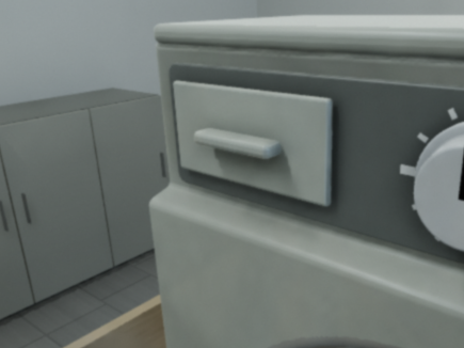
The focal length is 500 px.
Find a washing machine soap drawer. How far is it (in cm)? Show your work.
Position in the image: (255, 123)
Edges: (246, 185), (258, 89)
Size in pixels = √((258 − 246)² + (185 − 89)²) = 97 px
Physical size ≈ 5.0 cm
Distance = focal length × physical size / size in pixels = 500 × 5.0 / 97 = 25.8 cm
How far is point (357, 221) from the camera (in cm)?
22.2
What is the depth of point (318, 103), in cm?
21.1
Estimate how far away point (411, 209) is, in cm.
20.3
